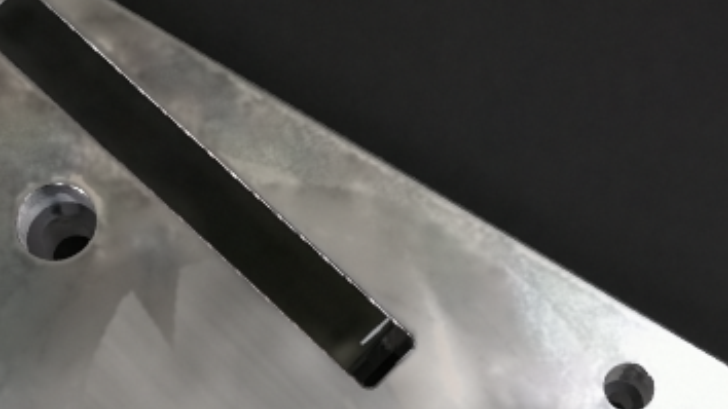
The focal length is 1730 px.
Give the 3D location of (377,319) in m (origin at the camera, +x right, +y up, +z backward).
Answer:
(0.002, -0.019, -0.288)

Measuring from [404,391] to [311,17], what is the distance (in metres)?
0.082

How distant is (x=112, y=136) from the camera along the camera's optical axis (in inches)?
11.78

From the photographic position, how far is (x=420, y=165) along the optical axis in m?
0.319

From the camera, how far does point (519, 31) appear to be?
327 mm

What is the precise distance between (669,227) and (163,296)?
0.304 ft

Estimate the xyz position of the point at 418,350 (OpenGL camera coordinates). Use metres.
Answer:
(0.009, -0.024, -0.286)

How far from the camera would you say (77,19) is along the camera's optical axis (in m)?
0.307

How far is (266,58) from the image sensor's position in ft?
1.070

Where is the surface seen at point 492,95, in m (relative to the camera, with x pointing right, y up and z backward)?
(0.024, 0.020, -0.323)

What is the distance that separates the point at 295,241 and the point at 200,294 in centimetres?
1.8

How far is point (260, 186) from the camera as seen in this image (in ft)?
0.971

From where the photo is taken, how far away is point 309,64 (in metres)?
0.326

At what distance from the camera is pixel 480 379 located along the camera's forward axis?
0.284m

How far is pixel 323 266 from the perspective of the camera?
0.291 meters
